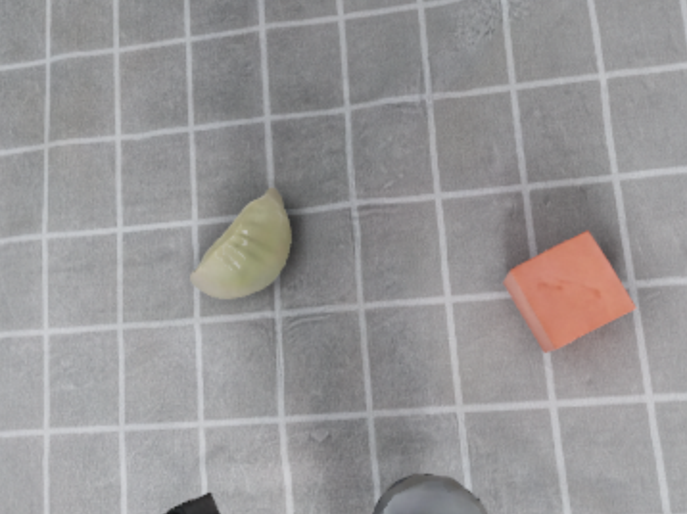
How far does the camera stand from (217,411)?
34.5 centimetres

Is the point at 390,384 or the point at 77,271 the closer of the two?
the point at 390,384

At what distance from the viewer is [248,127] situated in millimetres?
368

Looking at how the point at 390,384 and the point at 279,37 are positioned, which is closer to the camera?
the point at 390,384

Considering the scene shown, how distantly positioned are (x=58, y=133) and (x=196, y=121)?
73 millimetres

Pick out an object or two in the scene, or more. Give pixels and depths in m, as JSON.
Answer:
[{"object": "orange cube block", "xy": [572, 302], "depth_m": 0.302}]

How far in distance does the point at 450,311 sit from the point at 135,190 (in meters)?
0.163

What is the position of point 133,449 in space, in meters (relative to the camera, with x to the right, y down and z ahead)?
(-0.098, 0.089, 0.345)

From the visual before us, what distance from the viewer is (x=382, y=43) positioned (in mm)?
367

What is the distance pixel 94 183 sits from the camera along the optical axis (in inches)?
14.65

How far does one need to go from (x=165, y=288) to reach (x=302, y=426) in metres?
0.092

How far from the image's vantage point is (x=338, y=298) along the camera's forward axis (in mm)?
346

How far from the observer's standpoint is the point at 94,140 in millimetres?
376

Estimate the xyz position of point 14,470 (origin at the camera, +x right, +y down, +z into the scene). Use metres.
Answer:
(-0.157, 0.102, 0.350)

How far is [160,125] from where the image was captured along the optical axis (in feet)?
1.226

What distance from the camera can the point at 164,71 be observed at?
0.379 m

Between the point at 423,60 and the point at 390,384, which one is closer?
the point at 390,384

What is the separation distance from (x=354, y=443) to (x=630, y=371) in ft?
0.394
